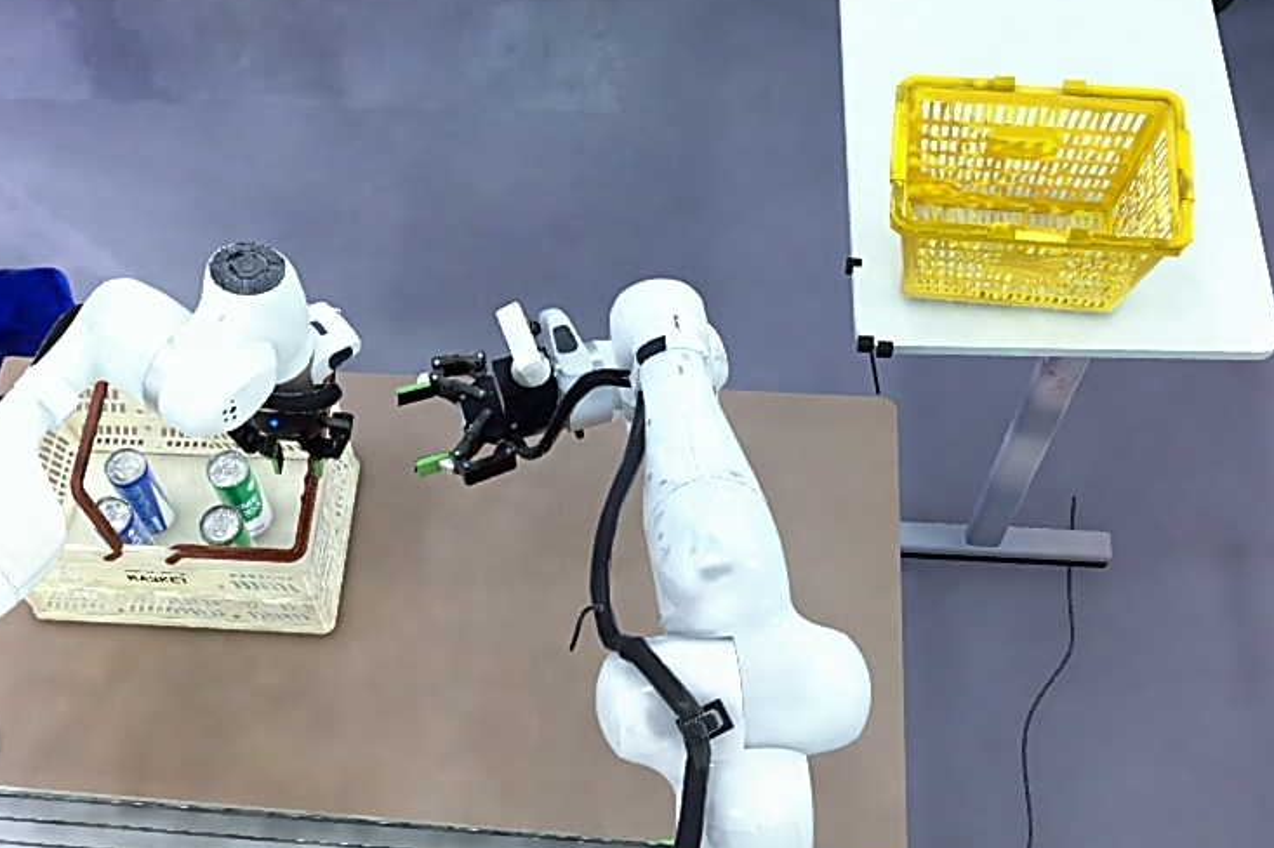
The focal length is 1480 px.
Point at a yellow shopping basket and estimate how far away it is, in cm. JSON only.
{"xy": [1168, 117], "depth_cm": 185.6}
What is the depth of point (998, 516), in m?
2.618
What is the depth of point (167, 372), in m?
1.318
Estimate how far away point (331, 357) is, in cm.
145.9
